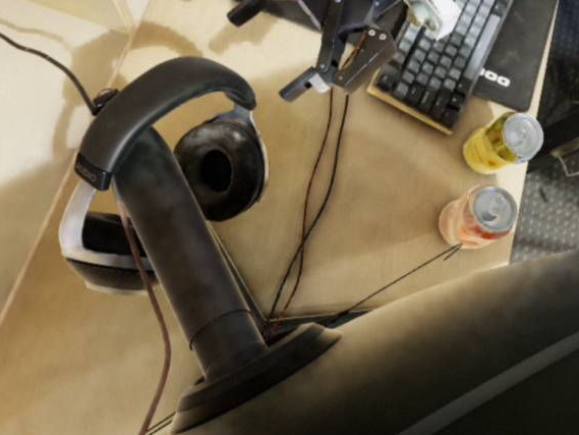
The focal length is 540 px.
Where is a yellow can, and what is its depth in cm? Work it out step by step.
Position in the image: (508, 140)
Endpoints: (494, 118), (511, 166)
Apparent size = √((511 − 494)² + (166 − 118)²) = 51 px
Real size ≈ 6.5 cm
Depth = focal length × real size / apparent size = 540 × 6.5 / 51 = 68.8 cm
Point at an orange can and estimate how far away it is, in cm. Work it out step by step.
Position in the image: (488, 203)
Endpoints: (463, 194), (494, 241)
Apparent size = √((494 − 463)² + (241 − 194)²) = 56 px
Real size ≈ 6.8 cm
Depth = focal length × real size / apparent size = 540 × 6.8 / 56 = 65.6 cm
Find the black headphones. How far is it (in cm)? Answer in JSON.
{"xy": [230, 183], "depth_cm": 56.7}
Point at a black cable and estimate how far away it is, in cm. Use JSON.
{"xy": [89, 103], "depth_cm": 43.3}
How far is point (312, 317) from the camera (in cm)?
66.3
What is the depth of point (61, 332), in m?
0.63
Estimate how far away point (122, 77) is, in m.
0.72
